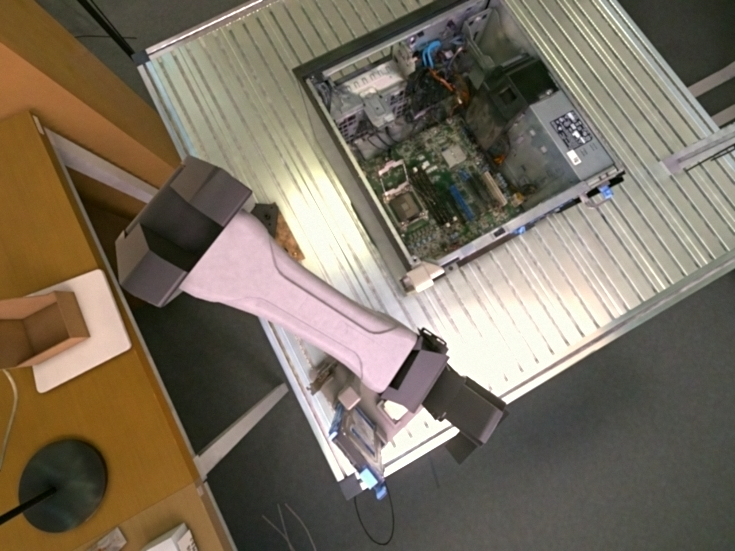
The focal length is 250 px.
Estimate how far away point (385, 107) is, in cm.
52.5
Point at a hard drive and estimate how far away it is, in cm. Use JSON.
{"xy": [370, 469], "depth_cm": 39.2}
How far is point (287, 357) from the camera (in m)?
0.58
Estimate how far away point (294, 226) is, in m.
0.60
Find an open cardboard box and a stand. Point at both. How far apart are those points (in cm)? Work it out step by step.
Open cardboard box: at (40, 326), depth ≈ 64.4 cm
Stand: at (57, 470), depth ≈ 59.2 cm
Gap in the image plane ≈ 34.2 cm
Depth gap = 64.4 - 59.2 = 5.2 cm
Distance = sqrt(gap in the image plane^2 + depth gap^2) = sqrt(34.2^2 + 5.2^2) = 34.6 cm
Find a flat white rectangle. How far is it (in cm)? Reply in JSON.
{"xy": [84, 359], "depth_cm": 63.4}
